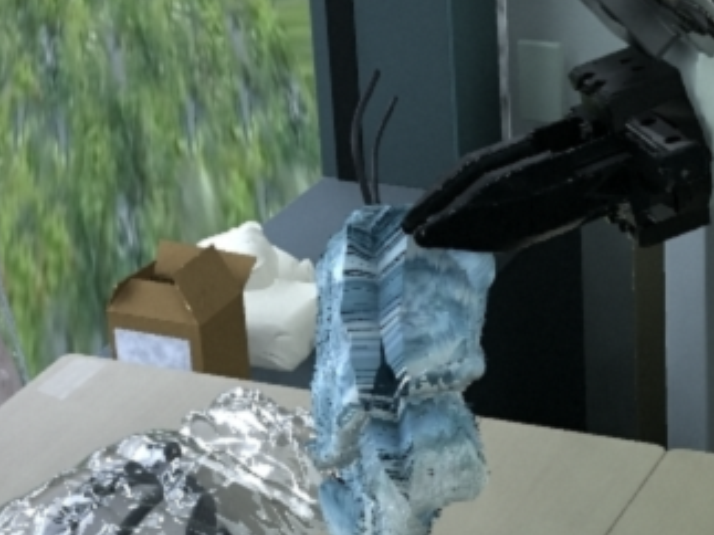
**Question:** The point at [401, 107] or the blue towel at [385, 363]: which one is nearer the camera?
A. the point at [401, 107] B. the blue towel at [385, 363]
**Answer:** B

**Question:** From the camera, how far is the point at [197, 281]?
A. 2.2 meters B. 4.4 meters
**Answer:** A

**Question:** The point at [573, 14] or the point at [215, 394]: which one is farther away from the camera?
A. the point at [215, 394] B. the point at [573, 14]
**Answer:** B

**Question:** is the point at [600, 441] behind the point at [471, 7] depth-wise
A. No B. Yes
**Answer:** A

